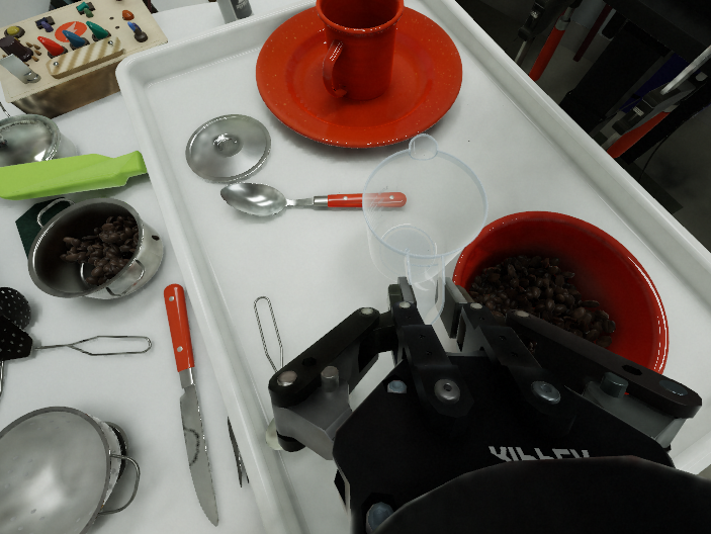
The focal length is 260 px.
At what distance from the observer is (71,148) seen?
327 mm

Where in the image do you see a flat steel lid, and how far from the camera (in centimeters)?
(246, 151), 31.6 centimeters

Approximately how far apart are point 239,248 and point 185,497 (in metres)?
0.22

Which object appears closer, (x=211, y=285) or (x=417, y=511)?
(x=417, y=511)

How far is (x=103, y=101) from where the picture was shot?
0.37m

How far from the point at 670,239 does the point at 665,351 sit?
0.14m

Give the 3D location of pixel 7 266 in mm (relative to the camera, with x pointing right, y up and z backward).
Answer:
(-362, -2, -290)

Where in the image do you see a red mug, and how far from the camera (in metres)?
(353, 38), 0.275 metres

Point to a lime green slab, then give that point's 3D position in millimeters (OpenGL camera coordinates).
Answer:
(87, 178), at (-278, 90, -289)

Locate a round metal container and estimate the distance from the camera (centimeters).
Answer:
(31,493), 20.6 centimeters

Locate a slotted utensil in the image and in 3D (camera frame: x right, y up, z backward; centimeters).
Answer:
(16, 340), at (-31.1, -6.9, -25.2)

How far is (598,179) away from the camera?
28.1 cm

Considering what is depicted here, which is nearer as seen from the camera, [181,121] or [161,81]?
[181,121]

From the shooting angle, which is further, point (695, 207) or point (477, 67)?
point (695, 207)

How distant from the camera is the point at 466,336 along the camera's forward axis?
0.369 ft

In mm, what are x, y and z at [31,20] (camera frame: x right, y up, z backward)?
(-432, 328, -384)

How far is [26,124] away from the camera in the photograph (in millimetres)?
315

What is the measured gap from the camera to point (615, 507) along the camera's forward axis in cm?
2.8

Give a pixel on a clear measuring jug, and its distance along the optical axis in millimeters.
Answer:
[420, 228], 256 millimeters

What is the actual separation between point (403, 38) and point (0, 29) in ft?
1.75

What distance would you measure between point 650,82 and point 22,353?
6.701ft

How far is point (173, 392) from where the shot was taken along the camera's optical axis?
0.24 metres

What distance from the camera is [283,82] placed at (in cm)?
33.9
